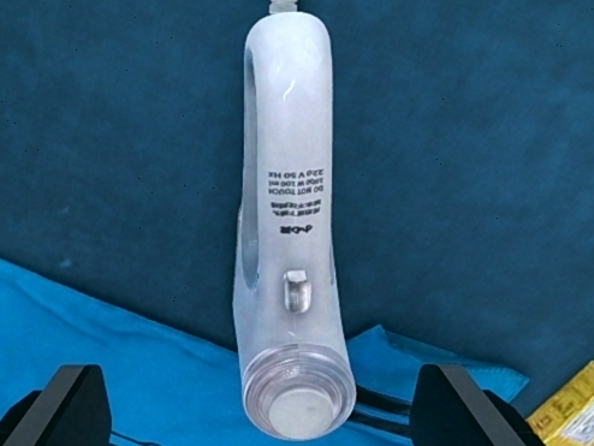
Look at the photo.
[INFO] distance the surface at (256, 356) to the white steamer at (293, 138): 0.10m
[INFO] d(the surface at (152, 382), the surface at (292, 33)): 0.26m
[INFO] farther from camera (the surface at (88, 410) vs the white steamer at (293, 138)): the white steamer at (293, 138)
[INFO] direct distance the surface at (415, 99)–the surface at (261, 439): 0.28m
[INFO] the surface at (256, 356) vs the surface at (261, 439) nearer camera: the surface at (256, 356)
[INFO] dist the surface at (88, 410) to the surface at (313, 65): 0.13m
